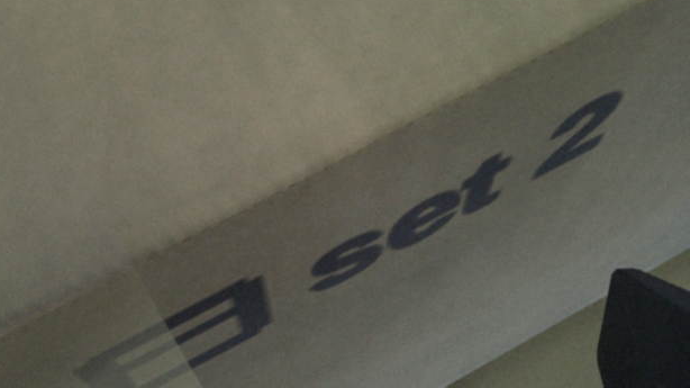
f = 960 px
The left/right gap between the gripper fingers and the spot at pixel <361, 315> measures 1.6 cm right.
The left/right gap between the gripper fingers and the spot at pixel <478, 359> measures 5.1 cm right.
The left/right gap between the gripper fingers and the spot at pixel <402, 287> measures 2.1 cm right.
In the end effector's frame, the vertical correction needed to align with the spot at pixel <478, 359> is 6.9 cm down.
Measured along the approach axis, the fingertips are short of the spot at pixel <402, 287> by 0.8 cm.
